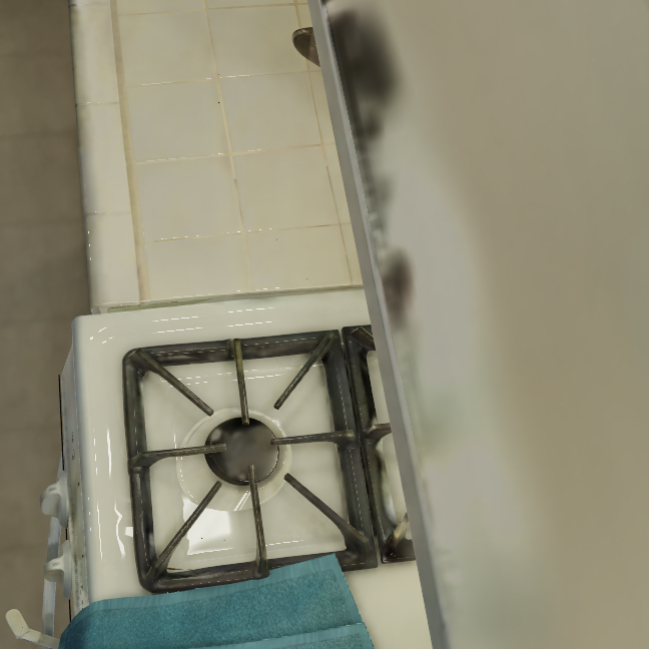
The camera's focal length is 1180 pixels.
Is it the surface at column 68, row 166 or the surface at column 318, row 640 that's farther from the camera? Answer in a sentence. The surface at column 68, row 166 is further.
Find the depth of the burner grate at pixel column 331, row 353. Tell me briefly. 1.24 metres, roughly.
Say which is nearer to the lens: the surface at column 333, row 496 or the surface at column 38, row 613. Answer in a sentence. The nearer one is the surface at column 333, row 496.
